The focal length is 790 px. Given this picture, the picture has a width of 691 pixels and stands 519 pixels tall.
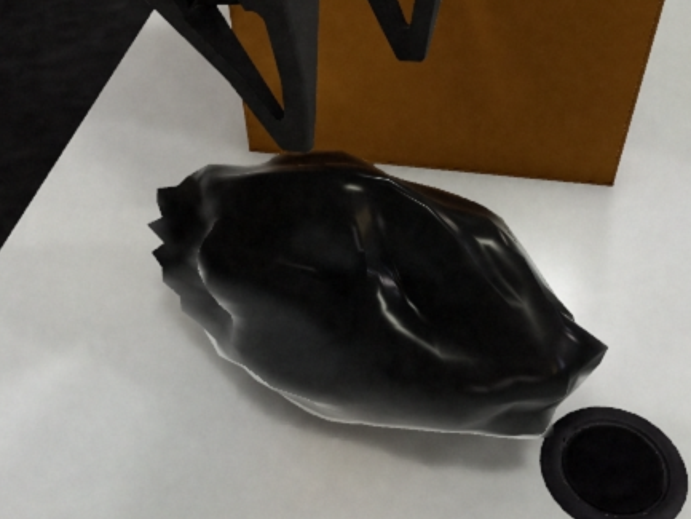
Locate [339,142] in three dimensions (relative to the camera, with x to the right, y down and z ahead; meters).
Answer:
(-0.005, -0.088, 0.601)

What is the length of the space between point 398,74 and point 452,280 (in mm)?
238

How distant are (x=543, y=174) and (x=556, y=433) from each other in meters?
0.22

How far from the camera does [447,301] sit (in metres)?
0.36

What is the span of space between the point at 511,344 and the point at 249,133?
0.33 metres

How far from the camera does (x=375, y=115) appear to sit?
57.7 cm

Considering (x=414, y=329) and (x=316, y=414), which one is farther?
(x=316, y=414)

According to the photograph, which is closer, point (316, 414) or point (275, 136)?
point (275, 136)

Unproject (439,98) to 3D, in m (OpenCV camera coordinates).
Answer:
(0.066, -0.113, 0.557)

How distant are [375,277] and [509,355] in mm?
70

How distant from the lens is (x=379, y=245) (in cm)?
36.4

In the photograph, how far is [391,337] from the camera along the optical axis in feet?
1.18

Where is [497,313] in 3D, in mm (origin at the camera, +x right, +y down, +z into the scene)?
(67, 24, 350)

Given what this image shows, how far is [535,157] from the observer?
577 mm

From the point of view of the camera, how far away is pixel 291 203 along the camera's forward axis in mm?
366

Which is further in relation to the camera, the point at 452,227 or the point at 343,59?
the point at 343,59

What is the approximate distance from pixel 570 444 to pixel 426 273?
5.72 inches

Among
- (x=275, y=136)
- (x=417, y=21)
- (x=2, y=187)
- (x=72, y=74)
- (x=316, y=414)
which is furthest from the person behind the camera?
(x=72, y=74)

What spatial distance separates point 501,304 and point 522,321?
12mm

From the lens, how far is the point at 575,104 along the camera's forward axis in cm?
54.0

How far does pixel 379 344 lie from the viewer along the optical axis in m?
0.36

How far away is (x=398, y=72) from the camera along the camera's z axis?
0.55 meters

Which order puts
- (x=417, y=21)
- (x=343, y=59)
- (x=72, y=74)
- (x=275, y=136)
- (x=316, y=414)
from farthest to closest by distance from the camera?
(x=72, y=74) → (x=343, y=59) → (x=316, y=414) → (x=417, y=21) → (x=275, y=136)
